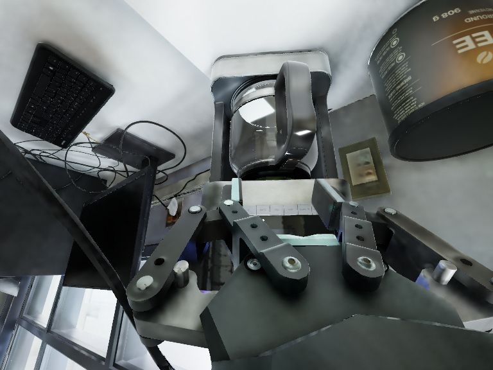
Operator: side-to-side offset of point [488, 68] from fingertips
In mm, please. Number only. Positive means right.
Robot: +233
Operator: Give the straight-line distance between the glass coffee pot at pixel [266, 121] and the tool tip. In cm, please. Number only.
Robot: 16.3
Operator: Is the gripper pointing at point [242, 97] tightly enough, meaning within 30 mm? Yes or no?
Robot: No.
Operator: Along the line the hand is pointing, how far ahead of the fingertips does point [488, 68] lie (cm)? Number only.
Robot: 9.3
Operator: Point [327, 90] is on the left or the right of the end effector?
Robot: right
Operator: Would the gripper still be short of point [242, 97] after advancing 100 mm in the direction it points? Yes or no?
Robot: Yes.
